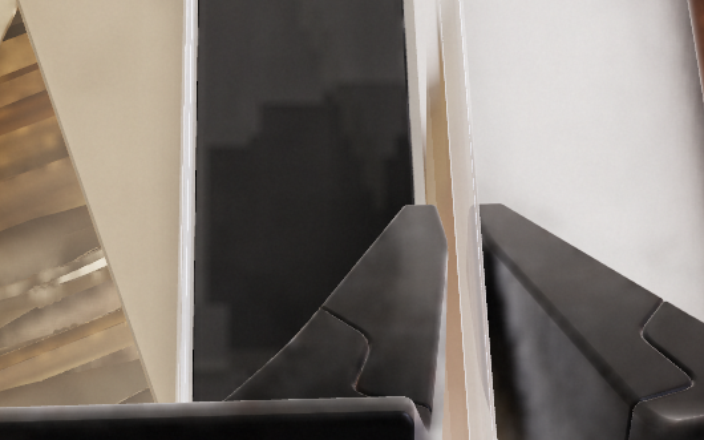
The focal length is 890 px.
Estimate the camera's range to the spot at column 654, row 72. About 0.185 meters.
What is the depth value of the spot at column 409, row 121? About 0.164 meters.
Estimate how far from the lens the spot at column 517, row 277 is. About 0.084 meters.
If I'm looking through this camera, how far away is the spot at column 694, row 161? About 0.180 meters.
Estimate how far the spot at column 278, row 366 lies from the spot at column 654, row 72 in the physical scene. About 0.143 meters.
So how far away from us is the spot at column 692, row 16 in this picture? About 0.177 meters.
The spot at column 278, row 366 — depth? About 0.067 meters.
